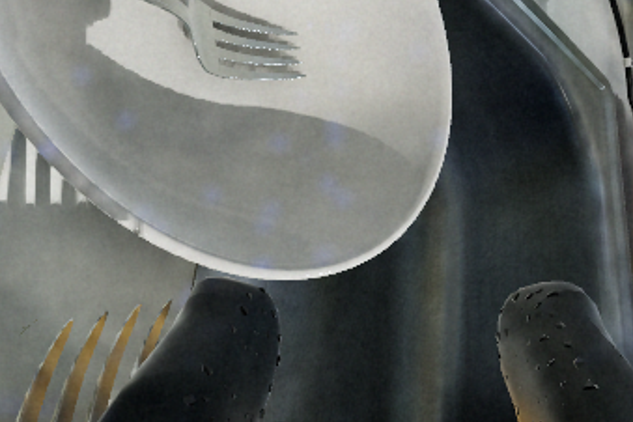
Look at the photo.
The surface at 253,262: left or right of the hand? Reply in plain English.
The answer is left.
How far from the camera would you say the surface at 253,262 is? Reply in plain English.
The depth is 15.3 cm.
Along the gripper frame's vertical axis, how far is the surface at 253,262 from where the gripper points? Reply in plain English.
Move 3.4 cm down.
